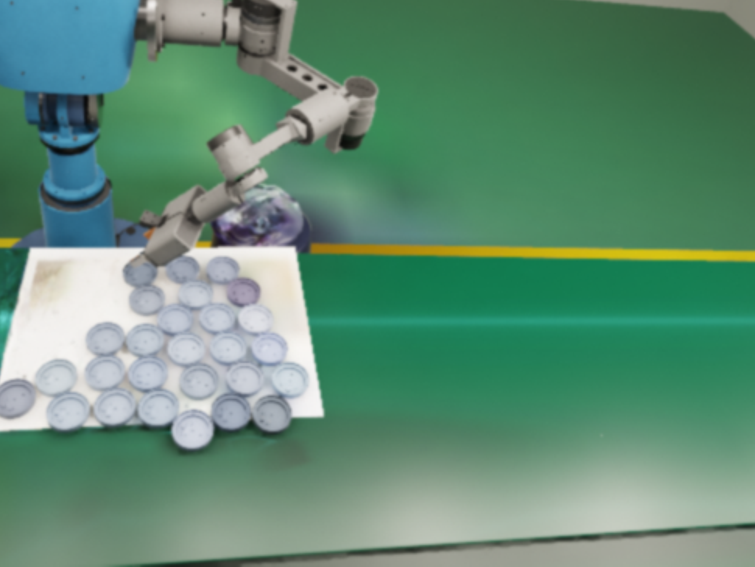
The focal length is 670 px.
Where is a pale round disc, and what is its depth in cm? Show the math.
Position in the image: (123, 407)
Edge pixels: (93, 408), (135, 408)
Size in the image = 135 − 93 = 42 px
Physical size ≈ 6.4 cm
Distance from the camera = focal length × physical size ÷ size in the image = 670 × 6.4 ÷ 42 = 102.1 cm
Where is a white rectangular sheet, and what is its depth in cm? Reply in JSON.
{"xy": [50, 296], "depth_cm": 119.9}
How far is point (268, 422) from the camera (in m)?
1.070
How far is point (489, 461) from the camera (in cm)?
108.2
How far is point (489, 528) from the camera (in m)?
1.002
